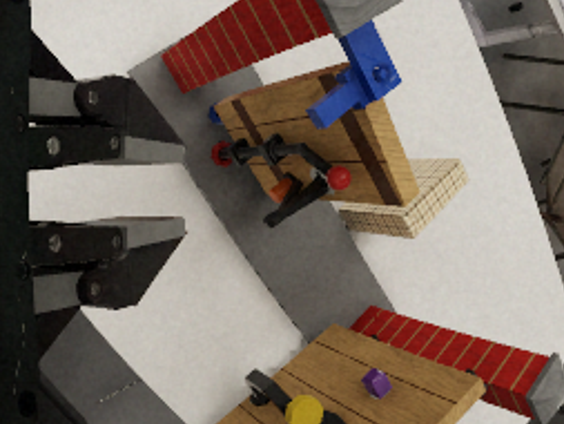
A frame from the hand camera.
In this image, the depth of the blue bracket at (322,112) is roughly 252 mm.
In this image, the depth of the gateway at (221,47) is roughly 332 mm.
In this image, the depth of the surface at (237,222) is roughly 475 mm.
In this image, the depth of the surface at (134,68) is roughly 415 mm.
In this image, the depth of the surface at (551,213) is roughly 1403 mm.
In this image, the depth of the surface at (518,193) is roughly 711 mm.
